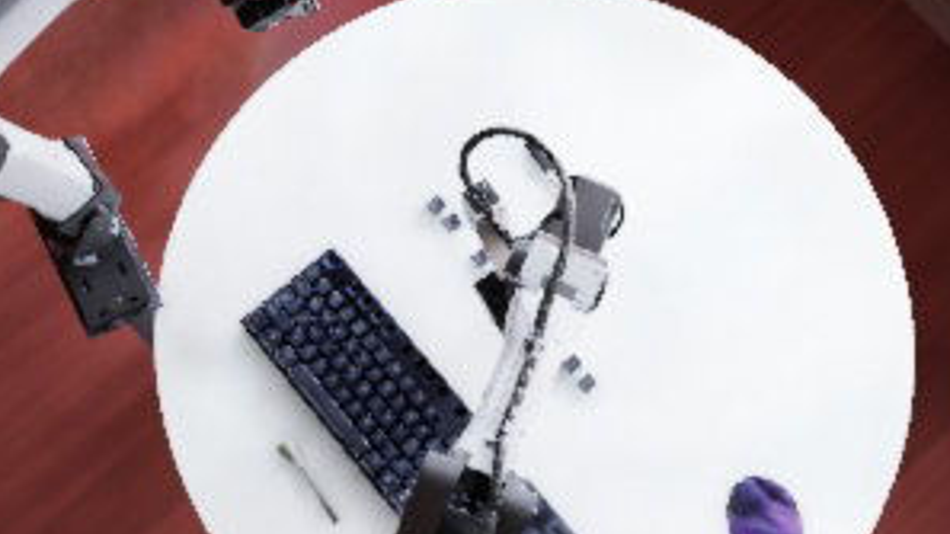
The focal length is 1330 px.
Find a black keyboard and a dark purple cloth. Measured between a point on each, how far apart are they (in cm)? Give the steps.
Black keyboard: at (366, 398), depth ≈ 137.0 cm
Dark purple cloth: at (766, 522), depth ≈ 136.0 cm
Offset in the image plane ≈ 42.8 cm
Depth offset = 137.0 - 136.0 = 1.0 cm
Distance = √(offset in the image plane² + depth offset²) = √(42.8² + 1.0²) = 42.8 cm
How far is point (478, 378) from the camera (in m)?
1.40
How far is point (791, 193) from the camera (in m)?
1.47
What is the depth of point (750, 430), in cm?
140.3
